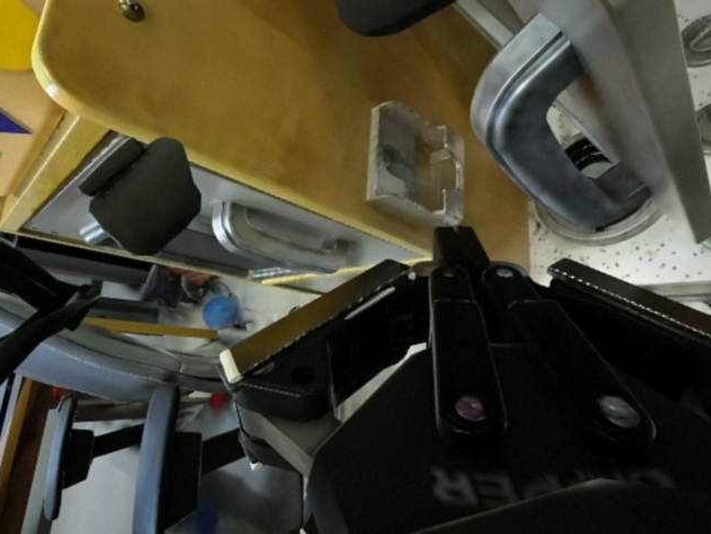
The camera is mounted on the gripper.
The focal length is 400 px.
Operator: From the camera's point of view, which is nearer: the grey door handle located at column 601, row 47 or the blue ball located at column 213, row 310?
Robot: the grey door handle
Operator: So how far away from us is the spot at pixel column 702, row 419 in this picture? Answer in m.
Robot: around 0.08 meters
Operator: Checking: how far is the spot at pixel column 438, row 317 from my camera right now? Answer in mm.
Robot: around 97 millimeters
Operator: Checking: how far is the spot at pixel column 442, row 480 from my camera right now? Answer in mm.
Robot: around 67 millimeters
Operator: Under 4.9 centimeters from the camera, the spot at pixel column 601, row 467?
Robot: no
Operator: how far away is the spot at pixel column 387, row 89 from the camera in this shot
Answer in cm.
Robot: around 30 centimeters
